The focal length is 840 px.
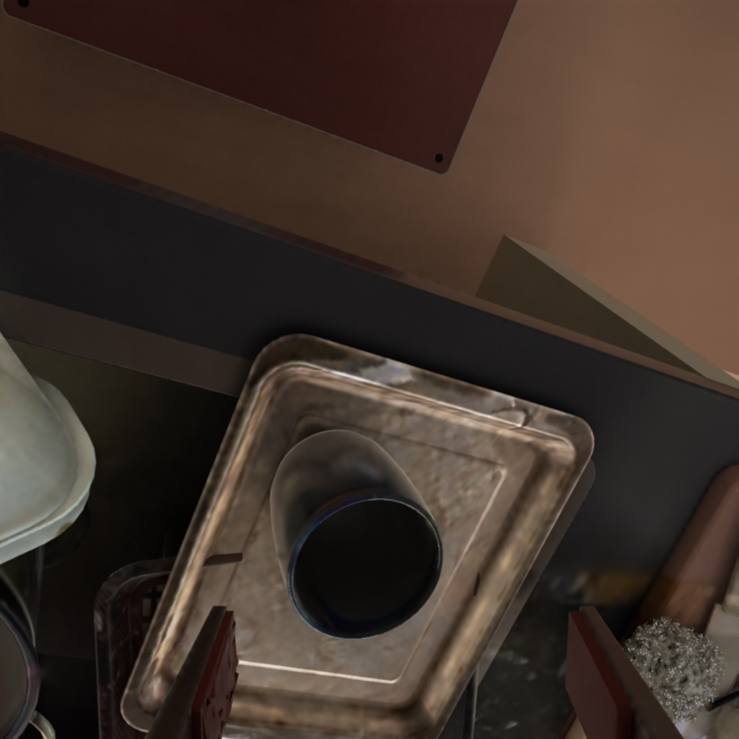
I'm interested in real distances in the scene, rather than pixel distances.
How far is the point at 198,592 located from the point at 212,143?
1.018m

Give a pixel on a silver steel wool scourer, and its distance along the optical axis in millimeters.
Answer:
(693,678), 542 millimeters

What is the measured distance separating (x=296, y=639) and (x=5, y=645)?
199mm

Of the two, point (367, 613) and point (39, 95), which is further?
point (39, 95)

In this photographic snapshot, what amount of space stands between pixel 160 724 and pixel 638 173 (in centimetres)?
157.9

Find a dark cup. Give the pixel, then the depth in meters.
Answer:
(333, 489), 0.383 meters

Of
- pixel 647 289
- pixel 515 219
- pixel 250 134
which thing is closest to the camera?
pixel 250 134

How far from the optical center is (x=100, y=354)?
407mm

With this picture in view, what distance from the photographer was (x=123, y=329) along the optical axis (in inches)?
15.93

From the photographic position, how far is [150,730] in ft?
0.531

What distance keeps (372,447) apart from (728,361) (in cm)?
161.1

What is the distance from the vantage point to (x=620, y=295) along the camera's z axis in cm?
168.6

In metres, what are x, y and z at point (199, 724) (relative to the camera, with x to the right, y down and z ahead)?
(-0.035, 0.072, 0.171)

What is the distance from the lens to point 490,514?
512mm

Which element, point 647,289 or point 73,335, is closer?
point 73,335

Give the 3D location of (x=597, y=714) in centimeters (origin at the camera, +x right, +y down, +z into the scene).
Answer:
(5.0, 7.6, 18.6)

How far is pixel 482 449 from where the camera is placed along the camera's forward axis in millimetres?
491

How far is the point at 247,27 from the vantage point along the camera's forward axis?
101.3 cm

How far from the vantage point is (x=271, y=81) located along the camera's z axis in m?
1.046
